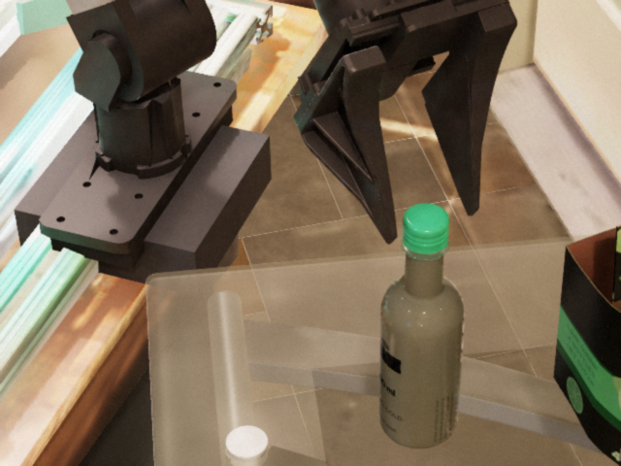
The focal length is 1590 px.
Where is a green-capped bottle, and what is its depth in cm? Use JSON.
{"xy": [432, 375], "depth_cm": 91.4}
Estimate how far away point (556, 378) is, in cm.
99.2
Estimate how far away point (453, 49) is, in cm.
84.9
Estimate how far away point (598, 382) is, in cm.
93.0
